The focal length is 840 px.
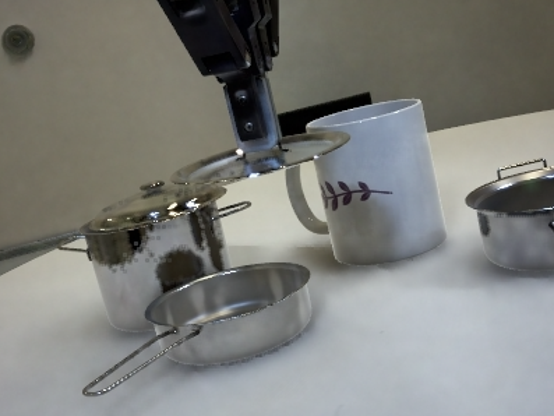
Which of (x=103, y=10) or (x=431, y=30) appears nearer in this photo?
(x=103, y=10)

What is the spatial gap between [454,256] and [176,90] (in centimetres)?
121.4

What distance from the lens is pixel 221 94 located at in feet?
5.584

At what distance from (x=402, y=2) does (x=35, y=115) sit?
779mm

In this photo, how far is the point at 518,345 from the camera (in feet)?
1.282

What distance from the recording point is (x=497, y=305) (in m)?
0.445

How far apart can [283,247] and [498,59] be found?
1.267m

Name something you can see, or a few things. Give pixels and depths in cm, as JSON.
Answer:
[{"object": "white mug", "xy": [383, 182], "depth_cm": 54.6}, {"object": "small steel frying pan", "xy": [183, 314], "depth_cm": 51.9}]

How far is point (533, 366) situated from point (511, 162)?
0.438m

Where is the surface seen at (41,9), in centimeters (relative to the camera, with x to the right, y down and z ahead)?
(-45.6, -38.4, 161.2)

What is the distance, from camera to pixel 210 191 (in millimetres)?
547

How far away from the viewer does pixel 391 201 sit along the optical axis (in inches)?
21.62

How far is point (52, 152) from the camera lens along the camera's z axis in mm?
1659

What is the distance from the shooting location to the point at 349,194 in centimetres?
55.5

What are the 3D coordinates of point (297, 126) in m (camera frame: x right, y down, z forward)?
(0.043, -0.168, 1.721)

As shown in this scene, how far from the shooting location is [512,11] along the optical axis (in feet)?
5.831

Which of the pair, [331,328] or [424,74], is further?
[424,74]

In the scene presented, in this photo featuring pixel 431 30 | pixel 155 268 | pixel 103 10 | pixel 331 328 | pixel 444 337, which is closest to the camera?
pixel 444 337
